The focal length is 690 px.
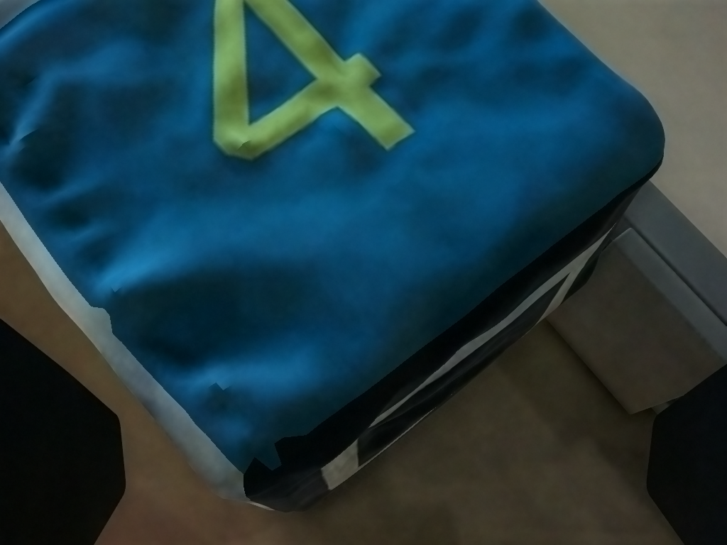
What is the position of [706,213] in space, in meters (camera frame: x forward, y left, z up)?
(0.185, -0.092, 0.016)

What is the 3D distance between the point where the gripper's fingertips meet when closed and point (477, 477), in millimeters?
68

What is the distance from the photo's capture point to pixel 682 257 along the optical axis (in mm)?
123

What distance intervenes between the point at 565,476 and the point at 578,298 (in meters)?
0.042

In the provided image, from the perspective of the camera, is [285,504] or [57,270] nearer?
[57,270]

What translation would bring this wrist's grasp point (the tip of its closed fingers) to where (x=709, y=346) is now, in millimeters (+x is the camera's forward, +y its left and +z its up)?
(21, -56, 12)

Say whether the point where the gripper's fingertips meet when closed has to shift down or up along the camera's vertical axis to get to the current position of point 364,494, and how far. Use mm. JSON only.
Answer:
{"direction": "down", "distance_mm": 25}

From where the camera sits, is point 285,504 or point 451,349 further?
point 285,504

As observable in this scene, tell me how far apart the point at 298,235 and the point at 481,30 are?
0.133 ft

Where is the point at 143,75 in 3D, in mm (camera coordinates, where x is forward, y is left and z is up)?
(95, 30, 27)

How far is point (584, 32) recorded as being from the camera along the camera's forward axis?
20.4 cm

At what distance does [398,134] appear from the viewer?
0.304ft

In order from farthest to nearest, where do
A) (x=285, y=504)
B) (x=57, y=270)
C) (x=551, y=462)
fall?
(x=551, y=462)
(x=285, y=504)
(x=57, y=270)

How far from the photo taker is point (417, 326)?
0.277 ft

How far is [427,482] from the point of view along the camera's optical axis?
15.7cm

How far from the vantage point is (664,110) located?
0.196 m

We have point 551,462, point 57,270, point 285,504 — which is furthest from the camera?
point 551,462

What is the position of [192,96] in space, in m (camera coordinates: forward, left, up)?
(0.096, 0.024, 0.024)

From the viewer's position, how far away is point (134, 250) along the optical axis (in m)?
0.088

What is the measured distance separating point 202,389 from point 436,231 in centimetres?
3.5

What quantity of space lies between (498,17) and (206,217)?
0.050 metres

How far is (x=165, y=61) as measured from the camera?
0.097 meters

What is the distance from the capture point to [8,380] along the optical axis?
0.221 feet

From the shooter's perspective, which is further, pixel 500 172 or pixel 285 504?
pixel 285 504

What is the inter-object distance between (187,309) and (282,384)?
0.015 m

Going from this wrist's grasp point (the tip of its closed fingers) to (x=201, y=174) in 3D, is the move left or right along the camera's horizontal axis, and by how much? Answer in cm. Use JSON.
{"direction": "left", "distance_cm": 2.5}

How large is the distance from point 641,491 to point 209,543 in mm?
97
